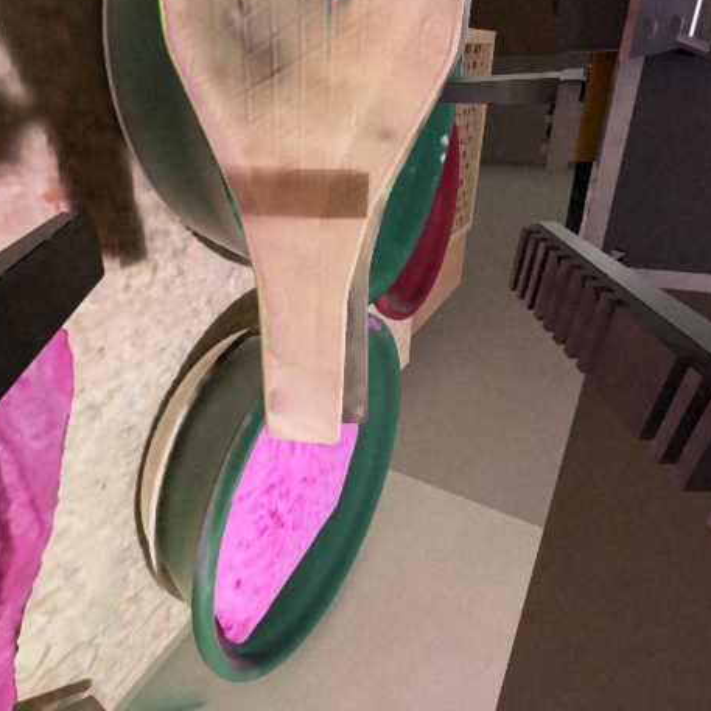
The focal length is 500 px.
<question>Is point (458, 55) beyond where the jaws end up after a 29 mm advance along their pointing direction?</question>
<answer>Yes</answer>
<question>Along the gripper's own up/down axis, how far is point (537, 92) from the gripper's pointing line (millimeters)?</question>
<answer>21 mm up</answer>
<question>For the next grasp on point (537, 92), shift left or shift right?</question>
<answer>Right</answer>
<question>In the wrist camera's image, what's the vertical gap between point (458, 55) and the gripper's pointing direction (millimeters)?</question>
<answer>31 mm up</answer>
